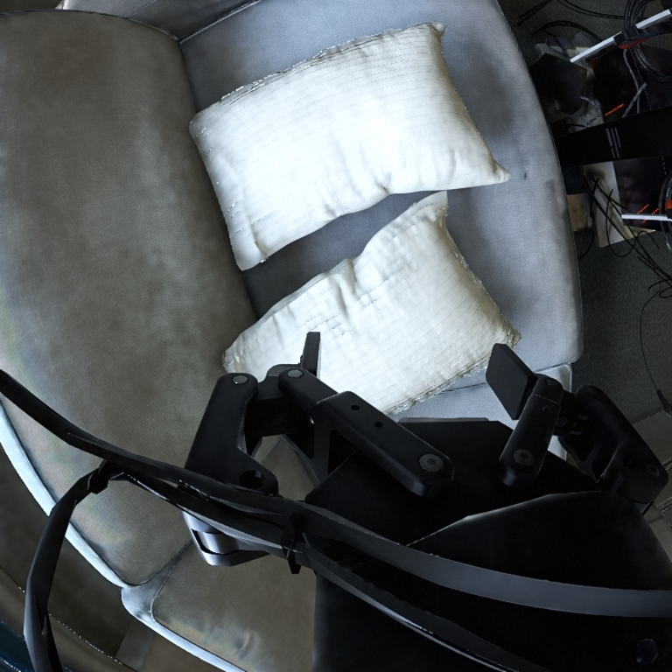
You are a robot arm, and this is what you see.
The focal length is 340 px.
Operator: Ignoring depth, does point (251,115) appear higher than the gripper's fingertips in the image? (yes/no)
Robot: Yes.
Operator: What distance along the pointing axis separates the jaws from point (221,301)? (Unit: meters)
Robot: 0.339
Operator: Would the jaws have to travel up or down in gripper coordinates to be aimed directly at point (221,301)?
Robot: down
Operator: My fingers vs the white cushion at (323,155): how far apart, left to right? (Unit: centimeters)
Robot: 5.8 left
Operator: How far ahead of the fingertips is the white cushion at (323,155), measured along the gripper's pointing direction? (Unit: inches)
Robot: 10.9
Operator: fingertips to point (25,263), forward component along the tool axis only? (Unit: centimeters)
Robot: 11.0
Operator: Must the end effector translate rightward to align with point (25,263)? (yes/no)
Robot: No.
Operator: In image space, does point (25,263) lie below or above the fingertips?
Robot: Above.
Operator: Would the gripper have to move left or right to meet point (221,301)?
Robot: left
